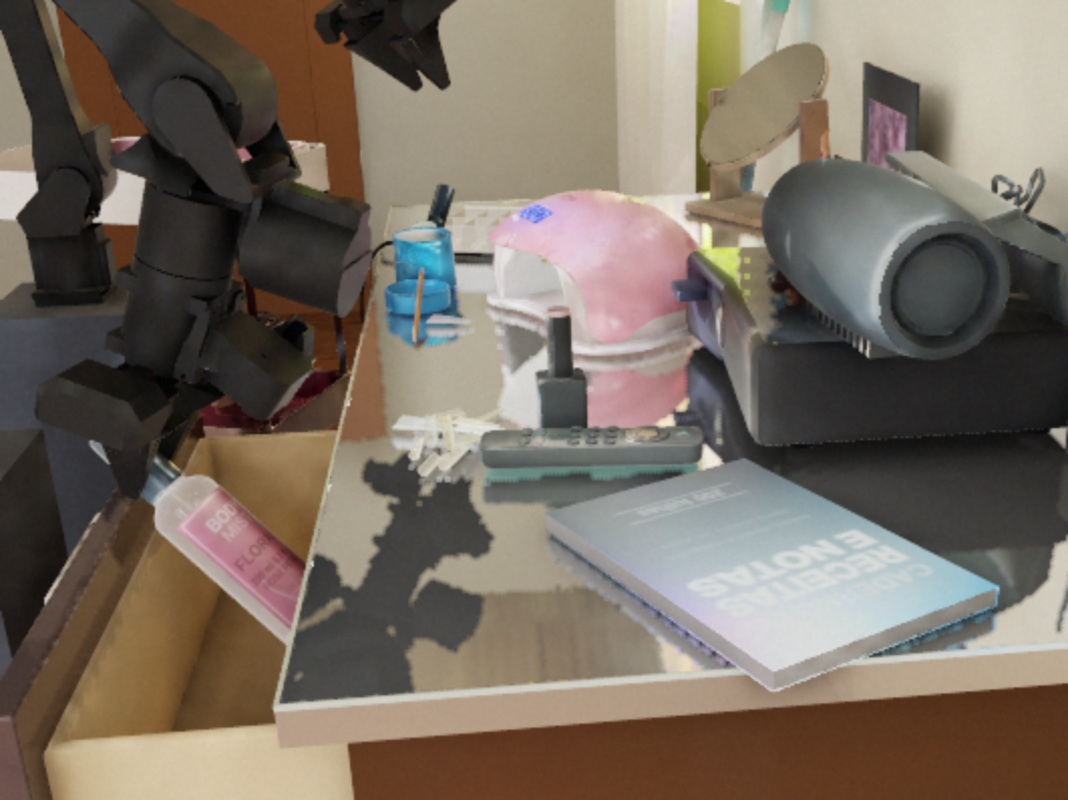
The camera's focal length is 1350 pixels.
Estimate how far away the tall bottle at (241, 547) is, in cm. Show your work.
Physical span ≈ 4.6 cm
Edge pixels: (213, 580), (263, 524)
Span in pixels = √((263 - 213)² + (580 - 524)²) = 75 px
Depth = focal length × physical span / span in pixels = 1350 × 4.6 / 75 = 82.8 cm
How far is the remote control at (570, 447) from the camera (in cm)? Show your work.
Physical span ≈ 14.3 cm
Edge pixels: (478, 447), (703, 447)
Span in pixels = 703 - 478 = 225 px
Depth = focal length × physical span / span in pixels = 1350 × 14.3 / 225 = 85.8 cm
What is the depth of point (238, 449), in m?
1.125
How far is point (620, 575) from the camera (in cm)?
71.5
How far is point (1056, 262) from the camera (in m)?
0.856
